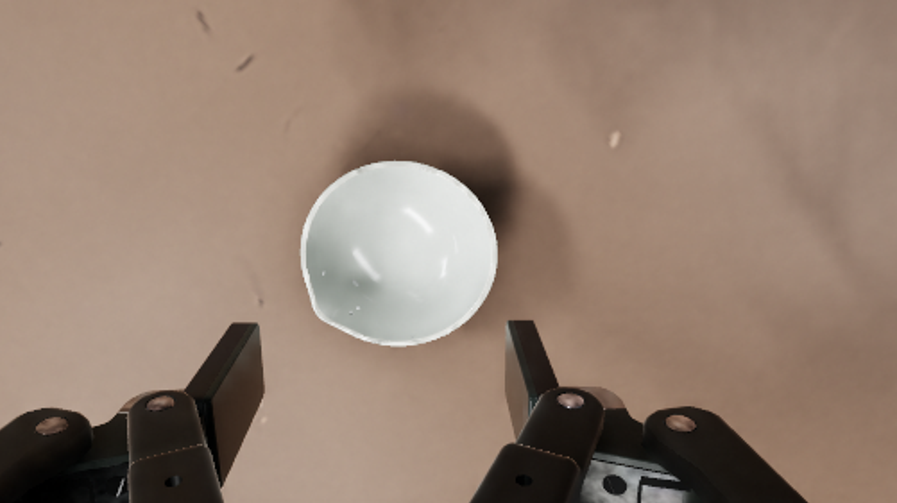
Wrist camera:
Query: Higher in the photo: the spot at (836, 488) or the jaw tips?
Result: The jaw tips.
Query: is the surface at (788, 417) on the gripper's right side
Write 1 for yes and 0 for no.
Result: 1
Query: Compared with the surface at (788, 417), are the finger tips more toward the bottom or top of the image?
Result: Top.
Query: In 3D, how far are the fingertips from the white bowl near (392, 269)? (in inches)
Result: 2.7 in.
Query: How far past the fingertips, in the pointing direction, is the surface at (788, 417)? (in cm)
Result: 7.4 cm.
